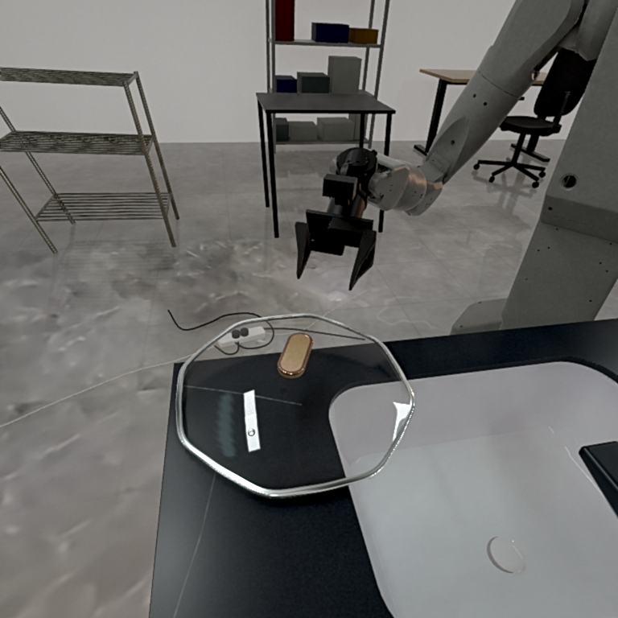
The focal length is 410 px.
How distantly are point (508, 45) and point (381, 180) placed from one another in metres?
0.438

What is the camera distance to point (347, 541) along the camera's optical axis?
1.318ft

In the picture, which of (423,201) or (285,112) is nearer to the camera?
(423,201)

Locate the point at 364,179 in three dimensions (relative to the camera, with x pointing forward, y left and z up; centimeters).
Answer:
(65.5, -9.0, 20.7)

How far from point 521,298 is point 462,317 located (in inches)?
16.61

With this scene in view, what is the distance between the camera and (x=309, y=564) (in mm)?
384

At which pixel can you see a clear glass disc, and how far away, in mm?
[346, 395], 506 mm

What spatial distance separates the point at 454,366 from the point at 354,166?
0.343 m

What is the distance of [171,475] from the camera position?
45.1 cm

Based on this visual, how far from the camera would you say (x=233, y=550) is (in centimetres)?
39.1

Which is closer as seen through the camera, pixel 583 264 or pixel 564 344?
pixel 564 344

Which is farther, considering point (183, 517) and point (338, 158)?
point (338, 158)

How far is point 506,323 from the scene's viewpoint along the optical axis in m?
1.050

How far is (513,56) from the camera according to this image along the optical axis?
2.657ft

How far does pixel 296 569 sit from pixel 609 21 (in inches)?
37.41

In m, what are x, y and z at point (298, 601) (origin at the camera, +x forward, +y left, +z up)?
(0.360, 0.009, -0.257)

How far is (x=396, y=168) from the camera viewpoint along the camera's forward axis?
70.3 centimetres

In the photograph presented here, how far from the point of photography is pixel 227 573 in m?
0.375
